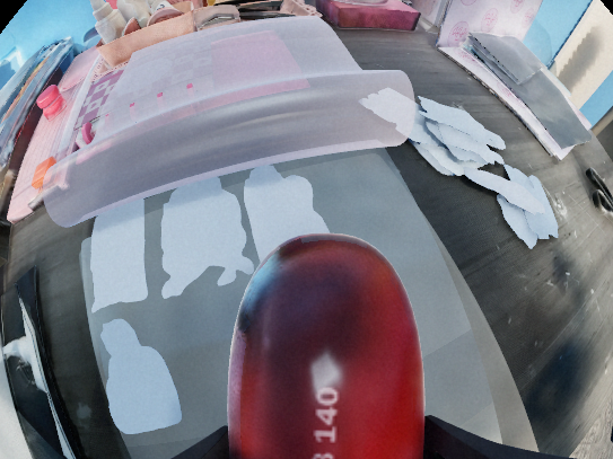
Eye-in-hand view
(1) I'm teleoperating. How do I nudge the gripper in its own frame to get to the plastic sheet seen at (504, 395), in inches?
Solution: right: 4.4 inches; down: 1.0 inches; forward: 1.4 inches
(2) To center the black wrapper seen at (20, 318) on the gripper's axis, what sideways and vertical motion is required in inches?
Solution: left: 9.1 inches; up: 0.6 inches
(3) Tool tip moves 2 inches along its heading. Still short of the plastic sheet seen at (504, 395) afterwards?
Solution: no
